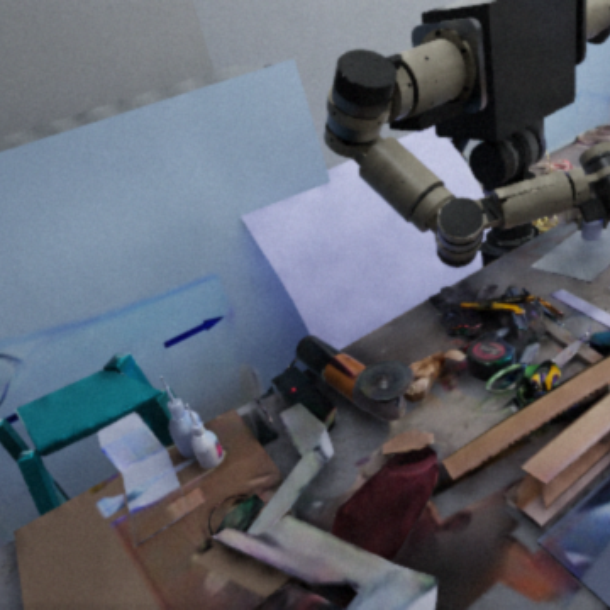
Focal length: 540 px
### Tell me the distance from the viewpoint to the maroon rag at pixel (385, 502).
Relative to the camera, the maroon rag at pixel (385, 502) sits at a depth of 0.740 meters.

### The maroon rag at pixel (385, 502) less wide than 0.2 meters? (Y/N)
Y.

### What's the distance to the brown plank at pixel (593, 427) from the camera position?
The camera sees the brown plank at pixel (593, 427) at a depth of 0.740 meters.

